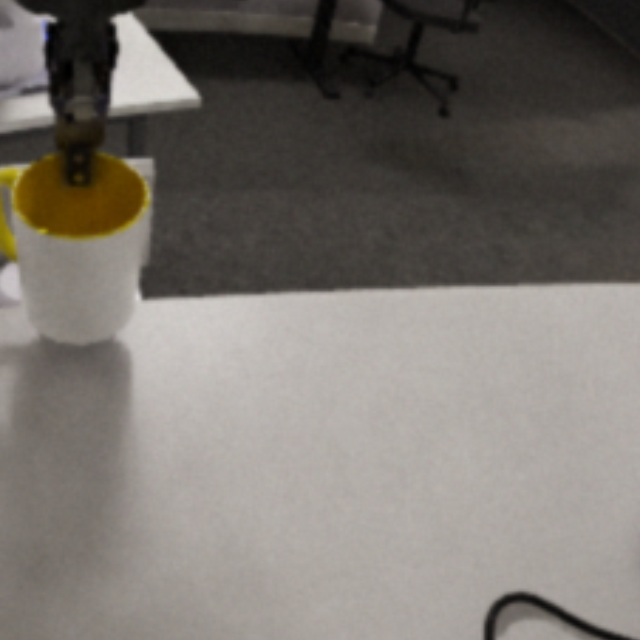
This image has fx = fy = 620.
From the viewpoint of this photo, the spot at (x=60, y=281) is 331 mm away.
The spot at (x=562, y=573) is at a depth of 393 mm.
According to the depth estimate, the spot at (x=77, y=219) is 391 mm from the camera.
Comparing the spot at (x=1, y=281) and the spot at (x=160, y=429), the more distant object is the spot at (x=1, y=281).
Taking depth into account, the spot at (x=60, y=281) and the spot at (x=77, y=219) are 78 mm apart.
